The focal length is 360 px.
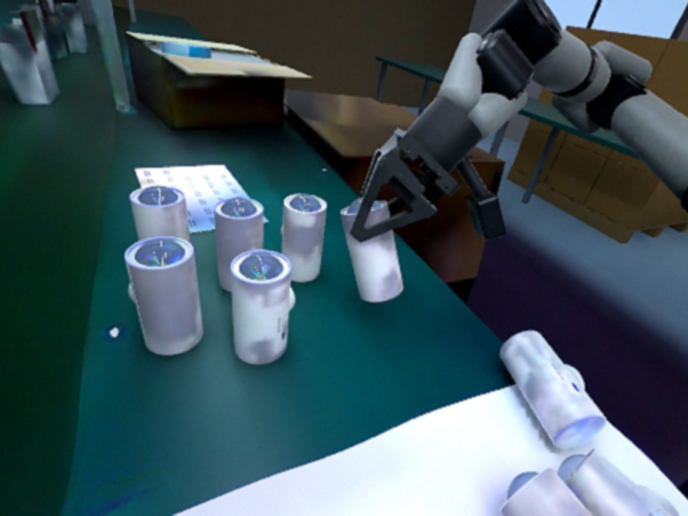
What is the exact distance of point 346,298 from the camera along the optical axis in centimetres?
43.6

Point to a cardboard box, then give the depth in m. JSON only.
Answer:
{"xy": [217, 98], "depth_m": 0.861}

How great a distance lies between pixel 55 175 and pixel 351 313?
20.45 inches

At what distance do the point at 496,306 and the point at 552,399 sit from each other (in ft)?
4.878

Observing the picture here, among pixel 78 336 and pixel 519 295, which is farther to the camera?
pixel 519 295

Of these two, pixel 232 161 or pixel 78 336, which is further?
pixel 232 161

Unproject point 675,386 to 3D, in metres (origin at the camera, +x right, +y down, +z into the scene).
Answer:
(1.373, 0.530, 1.356)

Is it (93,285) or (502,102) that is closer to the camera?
(502,102)

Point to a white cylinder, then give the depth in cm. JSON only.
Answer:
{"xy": [374, 260], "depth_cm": 35.6}

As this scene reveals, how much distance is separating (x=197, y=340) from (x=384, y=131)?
823 mm

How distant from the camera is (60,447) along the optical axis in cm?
27.3

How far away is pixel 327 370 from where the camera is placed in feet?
1.136

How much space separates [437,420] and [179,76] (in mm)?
829

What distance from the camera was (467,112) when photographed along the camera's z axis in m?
0.308

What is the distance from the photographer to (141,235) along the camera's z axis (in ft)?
1.280

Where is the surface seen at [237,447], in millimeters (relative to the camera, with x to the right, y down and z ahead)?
(-77, 141, 280)

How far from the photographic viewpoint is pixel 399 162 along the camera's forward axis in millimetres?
298

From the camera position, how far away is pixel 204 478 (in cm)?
26.1

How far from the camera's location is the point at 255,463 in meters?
0.271
